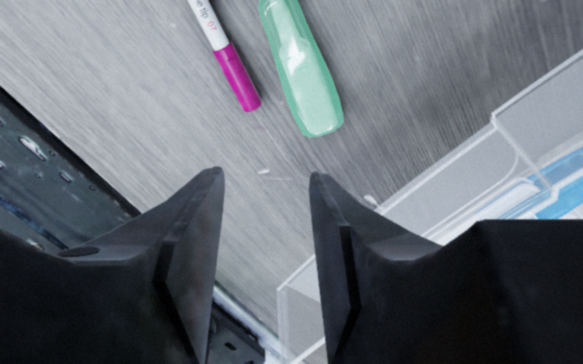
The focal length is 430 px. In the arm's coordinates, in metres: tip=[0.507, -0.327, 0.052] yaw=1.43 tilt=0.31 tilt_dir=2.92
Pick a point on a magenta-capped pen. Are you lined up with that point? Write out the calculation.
Magenta-capped pen: at (216, 35)
Going straight down, the gripper lands at: (261, 33)
Error right in the image ≈ -0.024 m
Error up in the image ≈ 0.003 m
Image right, in the arm's axes = (cos(yaw), sin(yaw)) = (cos(1.43), sin(1.43)) = (0.140, 0.990)
Image up, in the arm's axes = (-sin(yaw), cos(yaw)) = (-0.990, 0.140)
Move = error right * image right + error up * image up = -0.024 * (0.140, 0.990) + 0.003 * (-0.990, 0.140) = (-0.006, -0.023) m
Goal = tip + move = (0.507, -0.327) + (-0.006, -0.023) = (0.501, -0.350) m
Distance to move = sqrt((-0.006)^2 + (-0.023)^2) = 0.024 m
Lined up (within 0.02 m)? 0.024 >= 0.02, so no
